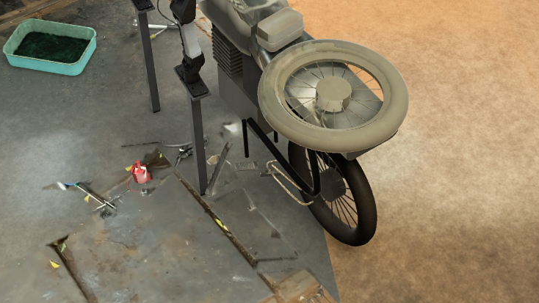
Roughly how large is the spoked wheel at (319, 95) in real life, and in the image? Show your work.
Physical span ≈ 56.9 cm
Edge pixels: (257, 95), (409, 95)
Apparent span = 409 - 257 = 152 px
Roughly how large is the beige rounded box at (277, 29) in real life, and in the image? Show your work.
Physical span ≈ 21.4 cm
Edge pixels: (257, 42), (302, 15)
Apparent span = √((302 - 257)² + (42 - 15)²) = 52 px
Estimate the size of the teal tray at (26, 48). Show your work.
Physical span ≈ 47.0 cm
Edge pixels: (8, 39), (92, 53)
Apparent span = √((92 - 8)² + (53 - 39)²) = 85 px
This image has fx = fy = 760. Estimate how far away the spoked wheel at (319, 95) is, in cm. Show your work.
Distance = focal length × physical span / apparent span = 760 × 56.9 / 152 = 284.5 cm
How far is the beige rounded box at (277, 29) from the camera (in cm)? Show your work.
Distance = focal length × physical span / apparent span = 760 × 21.4 / 52 = 312.8 cm
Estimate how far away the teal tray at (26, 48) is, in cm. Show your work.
Distance = focal length × physical span / apparent span = 760 × 47.0 / 85 = 420.2 cm
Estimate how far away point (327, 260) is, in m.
3.458
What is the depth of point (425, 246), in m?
3.528
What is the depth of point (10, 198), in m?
3.629
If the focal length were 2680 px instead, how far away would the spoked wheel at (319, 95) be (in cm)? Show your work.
Distance = focal length × physical span / apparent span = 2680 × 56.9 / 152 = 1003.2 cm
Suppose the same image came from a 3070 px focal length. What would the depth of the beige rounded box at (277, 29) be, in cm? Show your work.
Distance = focal length × physical span / apparent span = 3070 × 21.4 / 52 = 1263.4 cm
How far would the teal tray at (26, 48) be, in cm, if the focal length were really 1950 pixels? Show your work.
Distance = focal length × physical span / apparent span = 1950 × 47.0 / 85 = 1078.2 cm
